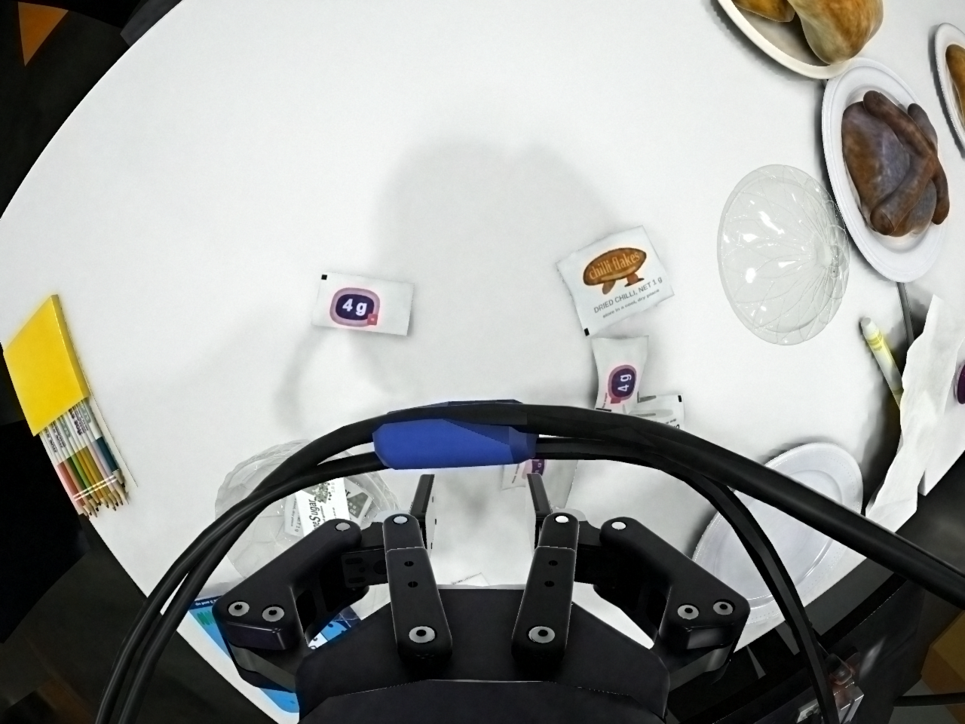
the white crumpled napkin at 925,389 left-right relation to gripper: right
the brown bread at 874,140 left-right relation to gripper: right
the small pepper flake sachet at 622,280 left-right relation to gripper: right
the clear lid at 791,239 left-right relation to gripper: right
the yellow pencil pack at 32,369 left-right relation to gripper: left
